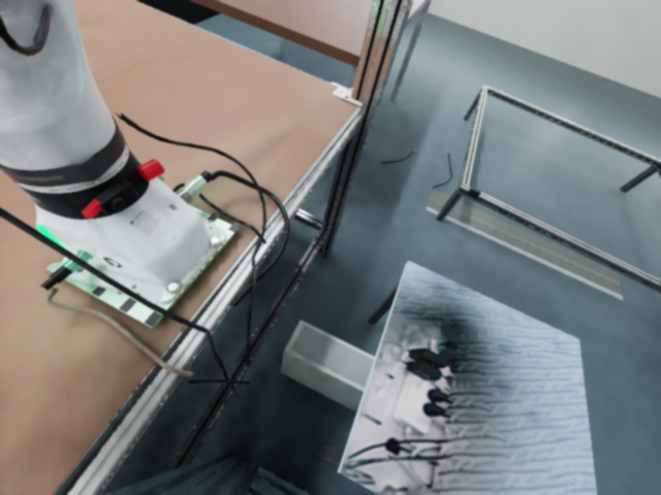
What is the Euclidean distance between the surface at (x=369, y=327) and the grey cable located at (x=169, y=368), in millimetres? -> 974 mm.
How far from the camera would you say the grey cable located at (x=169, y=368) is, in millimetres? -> 348 mm.
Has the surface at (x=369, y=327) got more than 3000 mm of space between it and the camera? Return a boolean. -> False
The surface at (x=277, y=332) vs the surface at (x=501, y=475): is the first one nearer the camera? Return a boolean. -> False
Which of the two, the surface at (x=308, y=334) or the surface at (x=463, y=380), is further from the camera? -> The surface at (x=308, y=334).
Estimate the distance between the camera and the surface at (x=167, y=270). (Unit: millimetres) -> 368 mm.
